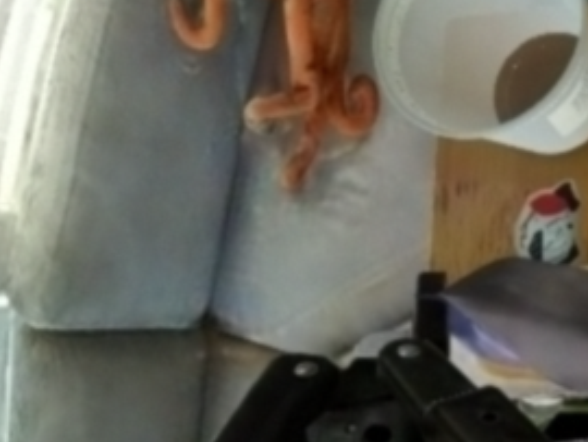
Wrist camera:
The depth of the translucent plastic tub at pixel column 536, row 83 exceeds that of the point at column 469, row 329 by 27.9 cm.
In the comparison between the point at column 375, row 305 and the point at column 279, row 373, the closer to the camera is the point at column 279, row 373.
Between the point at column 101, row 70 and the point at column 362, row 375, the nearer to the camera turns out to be the point at column 362, row 375.
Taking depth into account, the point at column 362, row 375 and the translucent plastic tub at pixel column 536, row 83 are 35.9 cm apart.
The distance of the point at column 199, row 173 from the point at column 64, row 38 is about 35.3 cm.
